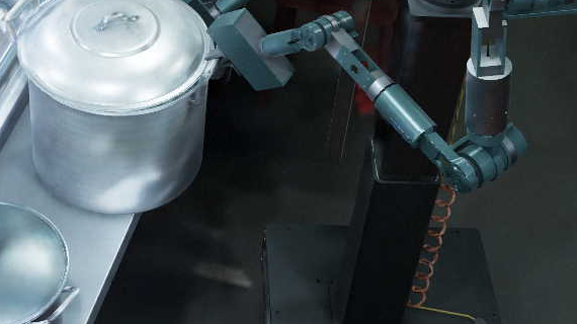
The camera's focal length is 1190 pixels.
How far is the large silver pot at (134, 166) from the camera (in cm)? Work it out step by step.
Actual size ≈ 34.5 cm
Edges: (32, 151), (204, 132)
Apparent size = √((204 - 32)² + (151 - 132)²) = 173 px
Distance from the camera = focal length · actual size / apparent size = 1190 · 34.5 / 173 = 237.3 cm
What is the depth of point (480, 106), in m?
1.79
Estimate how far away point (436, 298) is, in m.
2.90
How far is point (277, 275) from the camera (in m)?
2.92
